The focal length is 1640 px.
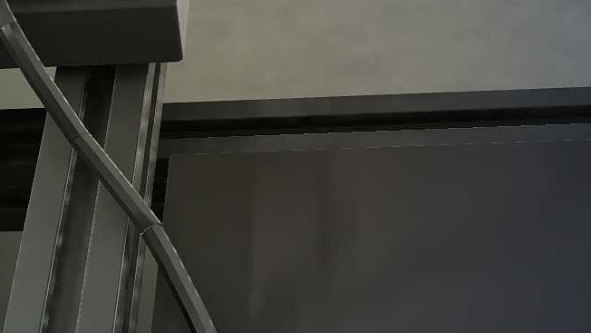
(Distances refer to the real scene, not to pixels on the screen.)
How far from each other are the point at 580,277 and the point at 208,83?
1.313 meters

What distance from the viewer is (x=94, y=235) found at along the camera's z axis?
459mm

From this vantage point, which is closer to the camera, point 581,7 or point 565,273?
point 565,273

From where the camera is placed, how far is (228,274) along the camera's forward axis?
479 millimetres

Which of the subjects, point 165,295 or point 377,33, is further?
point 377,33

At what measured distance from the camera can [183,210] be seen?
1.647 feet

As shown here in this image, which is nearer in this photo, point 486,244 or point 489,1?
point 486,244

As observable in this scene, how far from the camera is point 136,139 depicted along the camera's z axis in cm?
49.2

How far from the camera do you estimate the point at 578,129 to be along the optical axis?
53.1 cm

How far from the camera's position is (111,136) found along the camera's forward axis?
0.493 m

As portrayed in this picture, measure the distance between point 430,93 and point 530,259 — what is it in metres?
0.092

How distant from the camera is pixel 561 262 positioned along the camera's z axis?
1.559ft

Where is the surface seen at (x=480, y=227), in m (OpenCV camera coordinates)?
(0.055, 0.018, 0.489)

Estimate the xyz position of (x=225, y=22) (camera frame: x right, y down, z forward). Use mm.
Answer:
(-79, -163, 1853)

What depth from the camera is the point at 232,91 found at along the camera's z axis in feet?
5.753

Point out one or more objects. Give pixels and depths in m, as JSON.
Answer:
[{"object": "wires", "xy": [189, 294], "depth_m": 0.452}]

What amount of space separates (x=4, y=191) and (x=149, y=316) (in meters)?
0.961

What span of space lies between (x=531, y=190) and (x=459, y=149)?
2.9 centimetres
